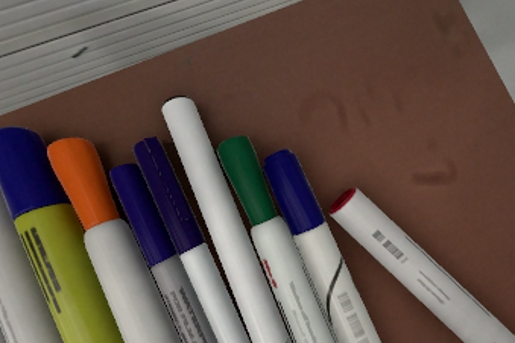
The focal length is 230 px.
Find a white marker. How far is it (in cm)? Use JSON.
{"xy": [252, 301], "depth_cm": 8.7}
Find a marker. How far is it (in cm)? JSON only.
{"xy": [231, 149], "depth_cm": 9.2}
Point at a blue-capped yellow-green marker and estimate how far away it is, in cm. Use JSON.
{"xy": [94, 320], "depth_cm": 8.2}
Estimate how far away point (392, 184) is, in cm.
11.1
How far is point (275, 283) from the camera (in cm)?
8.8
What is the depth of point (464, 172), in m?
0.114
